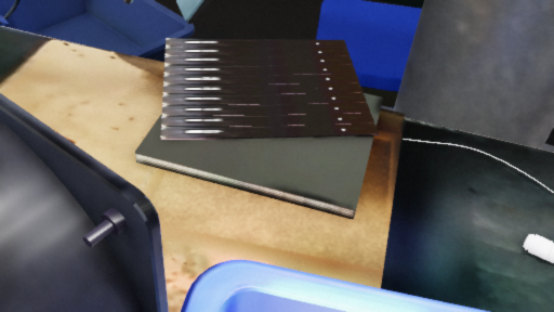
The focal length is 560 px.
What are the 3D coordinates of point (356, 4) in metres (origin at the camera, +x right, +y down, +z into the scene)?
(0.170, -0.322, 1.204)

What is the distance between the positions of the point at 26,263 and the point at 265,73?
12.81 inches

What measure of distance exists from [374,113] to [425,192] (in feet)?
0.261

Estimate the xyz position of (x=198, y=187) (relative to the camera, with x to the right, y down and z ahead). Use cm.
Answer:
(-5.4, 2.2, 39.0)

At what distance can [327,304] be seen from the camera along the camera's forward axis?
234 millimetres

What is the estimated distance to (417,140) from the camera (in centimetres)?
44.6

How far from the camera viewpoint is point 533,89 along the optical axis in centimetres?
47.9

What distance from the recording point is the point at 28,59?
0.488m

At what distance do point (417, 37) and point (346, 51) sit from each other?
7.9 centimetres

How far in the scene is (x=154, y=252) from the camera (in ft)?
0.572

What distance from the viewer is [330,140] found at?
422 mm

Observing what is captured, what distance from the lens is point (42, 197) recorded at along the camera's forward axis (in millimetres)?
183

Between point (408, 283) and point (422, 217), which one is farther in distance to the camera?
point (422, 217)

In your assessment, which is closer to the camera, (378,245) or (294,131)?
(378,245)

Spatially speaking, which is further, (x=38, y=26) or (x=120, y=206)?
(x=38, y=26)

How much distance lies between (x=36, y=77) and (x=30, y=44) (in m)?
0.056

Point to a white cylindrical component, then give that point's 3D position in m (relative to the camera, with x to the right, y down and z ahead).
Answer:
(537, 247), at (0.169, 0.059, 0.366)

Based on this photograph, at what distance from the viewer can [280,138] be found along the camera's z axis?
419mm
